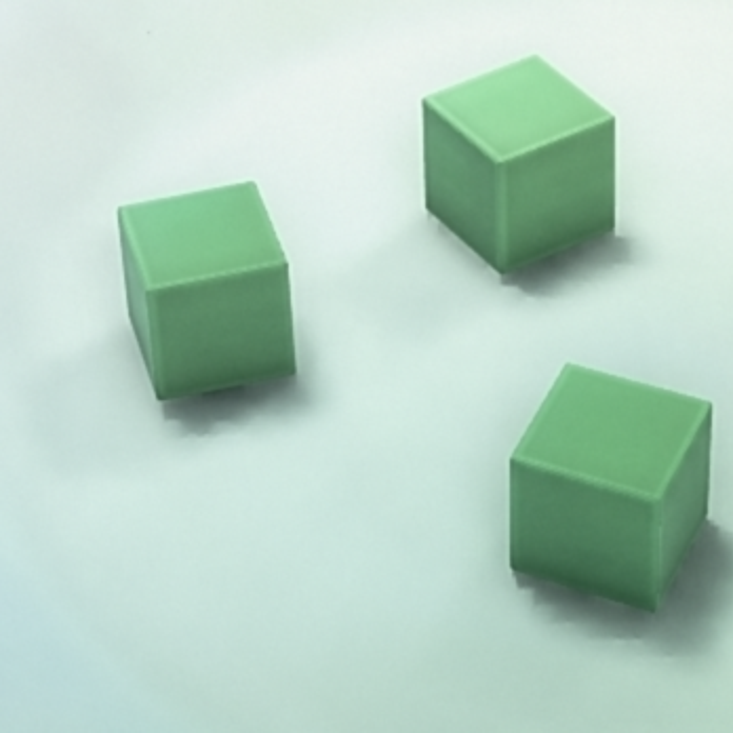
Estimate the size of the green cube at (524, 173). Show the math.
Physical span ≈ 2.7 cm
Endpoints: (486, 73), (554, 252)
Span in the image = √((554 − 486)² + (252 − 73)²) = 191 px
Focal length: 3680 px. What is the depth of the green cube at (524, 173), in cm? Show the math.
Distance from the camera = focal length × physical span / span in the image = 3680 × 2.7 / 191 = 52.0 cm
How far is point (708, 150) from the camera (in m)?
0.546
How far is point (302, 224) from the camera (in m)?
0.541
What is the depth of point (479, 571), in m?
0.477
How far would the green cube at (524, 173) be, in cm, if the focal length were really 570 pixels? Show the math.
Distance from the camera = focal length × physical span / span in the image = 570 × 2.7 / 191 = 8.1 cm
